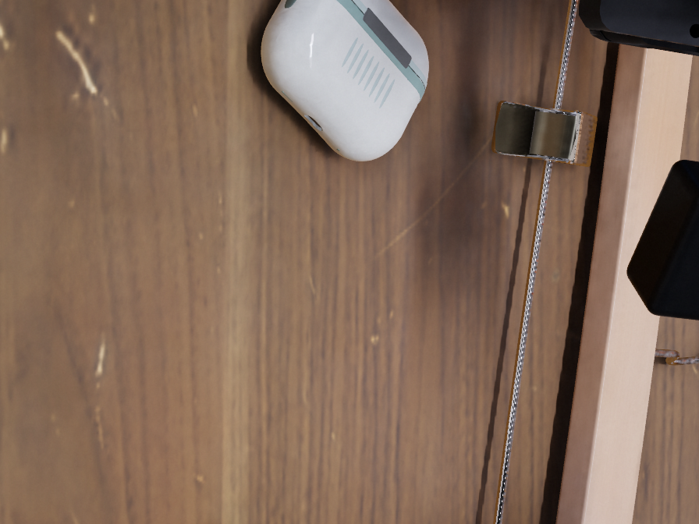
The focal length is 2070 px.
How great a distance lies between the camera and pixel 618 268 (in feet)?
2.356

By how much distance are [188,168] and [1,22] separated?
0.079 meters

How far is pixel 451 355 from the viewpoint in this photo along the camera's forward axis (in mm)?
688

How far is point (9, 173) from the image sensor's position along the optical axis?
0.541 meters

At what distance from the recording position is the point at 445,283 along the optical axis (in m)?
0.680

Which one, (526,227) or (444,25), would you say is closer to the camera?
(444,25)

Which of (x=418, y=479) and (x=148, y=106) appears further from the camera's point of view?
(x=418, y=479)

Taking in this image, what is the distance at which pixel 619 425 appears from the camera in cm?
72.9

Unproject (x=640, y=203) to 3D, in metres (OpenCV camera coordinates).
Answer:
(0.102, -0.020, 0.722)

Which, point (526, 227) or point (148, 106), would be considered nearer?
point (148, 106)

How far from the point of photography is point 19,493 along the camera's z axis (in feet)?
1.834

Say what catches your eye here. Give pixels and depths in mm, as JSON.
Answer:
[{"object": "white case", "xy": [353, 93], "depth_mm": 602}]

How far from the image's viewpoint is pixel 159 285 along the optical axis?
23.08 inches

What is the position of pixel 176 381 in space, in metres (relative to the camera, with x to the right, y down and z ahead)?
(-0.050, 0.035, 0.596)

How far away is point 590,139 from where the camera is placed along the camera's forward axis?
0.704 meters

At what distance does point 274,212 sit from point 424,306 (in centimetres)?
8.0

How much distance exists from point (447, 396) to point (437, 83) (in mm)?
106

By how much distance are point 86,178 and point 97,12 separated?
4.5 centimetres
